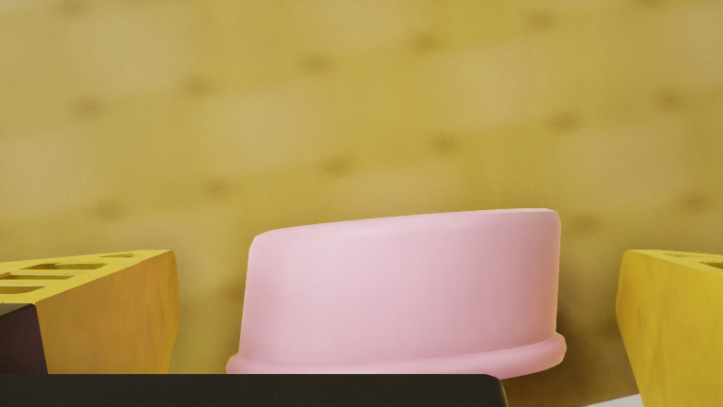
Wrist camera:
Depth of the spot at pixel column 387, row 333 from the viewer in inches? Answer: 4.8
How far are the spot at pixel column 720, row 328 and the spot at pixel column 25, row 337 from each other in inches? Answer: 3.6
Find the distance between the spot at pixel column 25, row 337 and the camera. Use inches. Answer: 3.7
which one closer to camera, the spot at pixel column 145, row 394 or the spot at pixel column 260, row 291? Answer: spot at pixel column 145, row 394
